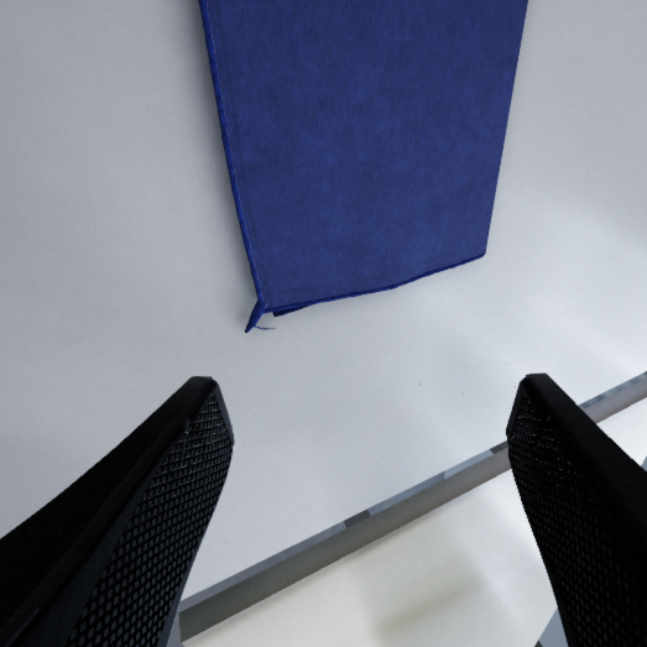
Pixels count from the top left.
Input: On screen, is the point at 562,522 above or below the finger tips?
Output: below
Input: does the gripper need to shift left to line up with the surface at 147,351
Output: yes
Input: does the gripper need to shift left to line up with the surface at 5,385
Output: yes
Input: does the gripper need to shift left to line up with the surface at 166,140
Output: yes
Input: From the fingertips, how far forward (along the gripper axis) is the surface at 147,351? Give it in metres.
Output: 0.082 m
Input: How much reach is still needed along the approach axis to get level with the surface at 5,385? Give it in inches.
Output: 2.3 in
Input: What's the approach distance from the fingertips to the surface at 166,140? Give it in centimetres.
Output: 9.7 cm
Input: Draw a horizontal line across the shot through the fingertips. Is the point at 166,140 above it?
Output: yes
